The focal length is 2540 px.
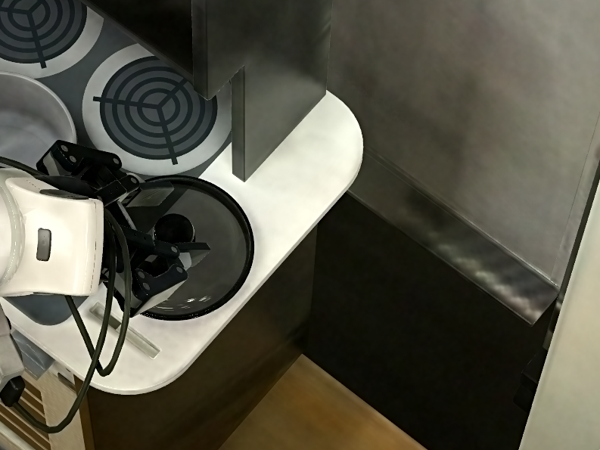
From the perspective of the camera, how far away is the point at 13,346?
1.750 meters

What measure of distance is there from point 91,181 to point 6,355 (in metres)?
0.168

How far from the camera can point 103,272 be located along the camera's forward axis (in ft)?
5.825

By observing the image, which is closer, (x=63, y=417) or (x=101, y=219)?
(x=101, y=219)

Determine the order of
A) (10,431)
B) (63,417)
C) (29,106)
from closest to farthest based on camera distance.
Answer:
(29,106)
(63,417)
(10,431)

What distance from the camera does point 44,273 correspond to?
1.674m

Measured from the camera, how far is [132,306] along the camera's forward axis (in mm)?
1772

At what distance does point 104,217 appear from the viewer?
1.751 m

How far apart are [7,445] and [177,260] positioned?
514 mm

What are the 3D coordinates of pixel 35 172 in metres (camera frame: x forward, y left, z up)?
(1.792, 0.187, 0.037)

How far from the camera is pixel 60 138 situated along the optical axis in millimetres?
1937

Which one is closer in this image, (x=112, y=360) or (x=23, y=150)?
(x=112, y=360)

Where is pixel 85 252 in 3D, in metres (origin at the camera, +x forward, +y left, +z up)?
(1.664, 0.141, -0.018)

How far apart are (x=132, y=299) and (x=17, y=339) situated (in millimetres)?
181

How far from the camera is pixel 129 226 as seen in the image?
1.805 m

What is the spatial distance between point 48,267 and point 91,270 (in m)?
0.029

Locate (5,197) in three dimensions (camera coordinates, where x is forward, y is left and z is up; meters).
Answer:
(1.674, 0.194, 0.018)

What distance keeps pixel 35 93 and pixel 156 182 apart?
125mm

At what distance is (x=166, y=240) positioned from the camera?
6.137 feet

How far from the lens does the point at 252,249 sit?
190.0 centimetres

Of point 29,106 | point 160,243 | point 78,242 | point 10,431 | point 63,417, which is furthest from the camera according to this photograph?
point 10,431
